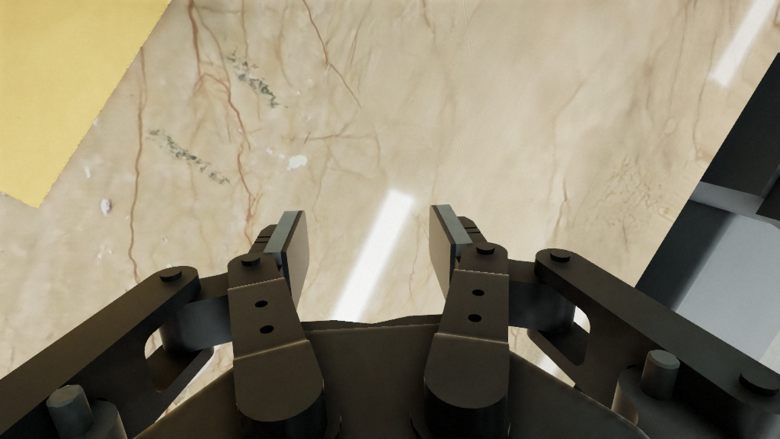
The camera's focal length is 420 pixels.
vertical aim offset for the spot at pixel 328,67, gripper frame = Up by 54 millimeters
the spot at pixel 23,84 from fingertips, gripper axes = Left by 155 millimeters, up by 49 millimeters and forward by 70 millimeters
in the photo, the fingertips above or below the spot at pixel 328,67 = Below
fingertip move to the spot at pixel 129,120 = Left by 118 millimeters, up by 31 millimeters and forward by 82 millimeters
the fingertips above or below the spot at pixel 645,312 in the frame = Above
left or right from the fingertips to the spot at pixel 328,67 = Left
